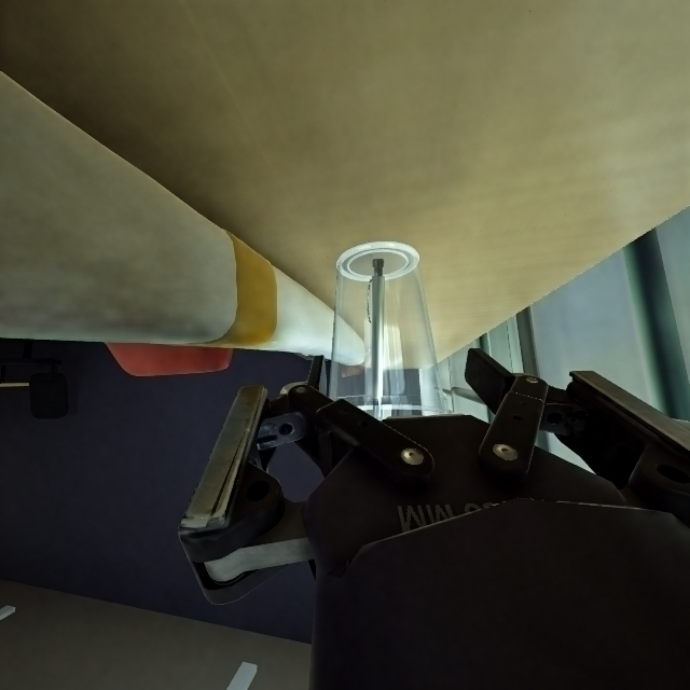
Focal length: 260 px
Query: How far is pixel (x=468, y=466) from me, looking through this camera, in mm?
Result: It's about 75 millimeters away.
Query: which is nearer, pixel (x=469, y=239) or pixel (x=188, y=134)
Result: Pixel (x=188, y=134) is closer.
Query: Looking at this photo, is pixel (x=302, y=83) or pixel (x=576, y=587) farther from where the picture was taken?
Result: Probably pixel (x=302, y=83).
